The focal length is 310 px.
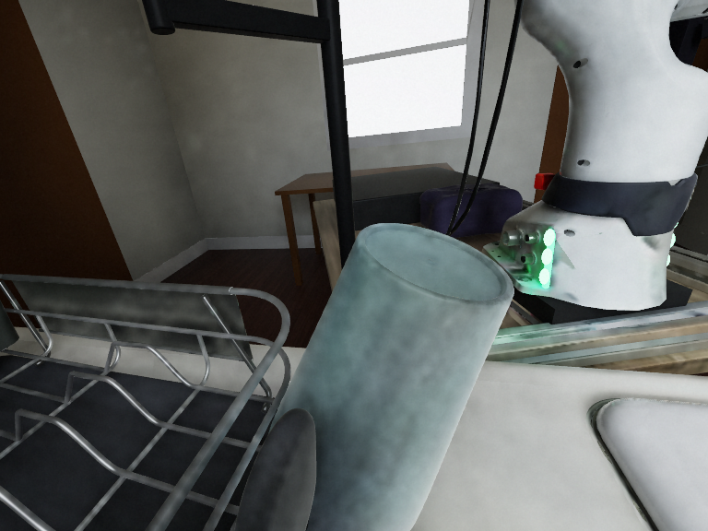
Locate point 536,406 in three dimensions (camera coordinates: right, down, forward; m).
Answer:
(0.133, 0.105, 0.244)

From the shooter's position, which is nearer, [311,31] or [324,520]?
[324,520]

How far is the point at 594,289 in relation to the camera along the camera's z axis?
385mm

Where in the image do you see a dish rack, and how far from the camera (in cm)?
(285, 455), 7.2 cm

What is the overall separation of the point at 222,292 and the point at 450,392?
0.471 ft

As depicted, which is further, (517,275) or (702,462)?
(517,275)

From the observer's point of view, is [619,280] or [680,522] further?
[619,280]

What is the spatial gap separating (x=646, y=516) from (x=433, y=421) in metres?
0.165

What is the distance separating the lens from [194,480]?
83 millimetres

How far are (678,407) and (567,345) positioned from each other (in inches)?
5.84

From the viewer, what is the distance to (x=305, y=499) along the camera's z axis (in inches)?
3.68

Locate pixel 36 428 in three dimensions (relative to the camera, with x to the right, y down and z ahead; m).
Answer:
(-0.209, 0.107, 0.179)

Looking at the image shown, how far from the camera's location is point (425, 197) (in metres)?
0.805

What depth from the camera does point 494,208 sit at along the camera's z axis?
2.438ft

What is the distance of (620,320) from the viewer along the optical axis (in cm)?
40.2

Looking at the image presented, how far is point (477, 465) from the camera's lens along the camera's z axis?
0.671ft

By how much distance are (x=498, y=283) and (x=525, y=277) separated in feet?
1.253

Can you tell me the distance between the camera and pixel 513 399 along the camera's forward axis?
0.250 m
